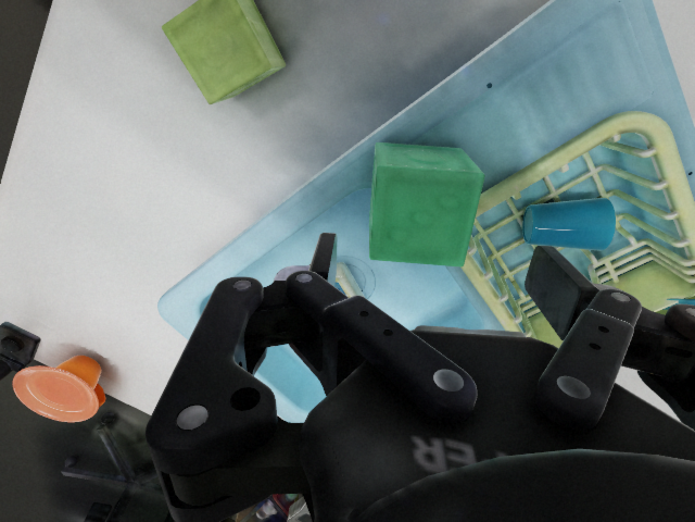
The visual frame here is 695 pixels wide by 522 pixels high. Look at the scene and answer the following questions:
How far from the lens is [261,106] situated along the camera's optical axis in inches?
12.44

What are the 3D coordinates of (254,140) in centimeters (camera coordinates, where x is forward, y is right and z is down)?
(33.1, -8.4, -10.8)

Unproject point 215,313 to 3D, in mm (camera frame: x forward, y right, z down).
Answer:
(98, -35, 14)

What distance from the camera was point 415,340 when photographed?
0.277 feet

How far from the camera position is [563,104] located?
21.5 cm

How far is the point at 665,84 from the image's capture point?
206 millimetres

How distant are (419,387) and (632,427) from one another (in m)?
0.04

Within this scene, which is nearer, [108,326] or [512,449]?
[512,449]

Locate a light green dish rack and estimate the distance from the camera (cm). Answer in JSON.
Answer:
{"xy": [668, 163], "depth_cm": 21.9}

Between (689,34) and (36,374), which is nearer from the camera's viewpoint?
(689,34)

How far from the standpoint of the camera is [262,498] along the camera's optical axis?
81 mm

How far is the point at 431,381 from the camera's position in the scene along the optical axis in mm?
74

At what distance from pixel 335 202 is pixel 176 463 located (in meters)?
0.20

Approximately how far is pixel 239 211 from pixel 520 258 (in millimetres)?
270

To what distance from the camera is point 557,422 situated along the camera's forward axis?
7.3 cm

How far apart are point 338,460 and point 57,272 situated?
478mm

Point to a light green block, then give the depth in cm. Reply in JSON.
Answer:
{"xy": [232, 65], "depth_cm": 25.4}

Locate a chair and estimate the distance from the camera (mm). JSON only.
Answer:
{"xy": [97, 509], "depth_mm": 1417}

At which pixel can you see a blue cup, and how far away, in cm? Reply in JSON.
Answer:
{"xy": [559, 219], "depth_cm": 27.2}

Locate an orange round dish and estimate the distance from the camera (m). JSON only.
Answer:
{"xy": [39, 385], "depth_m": 0.444}

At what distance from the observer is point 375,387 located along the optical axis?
0.08 metres

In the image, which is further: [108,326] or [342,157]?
[108,326]
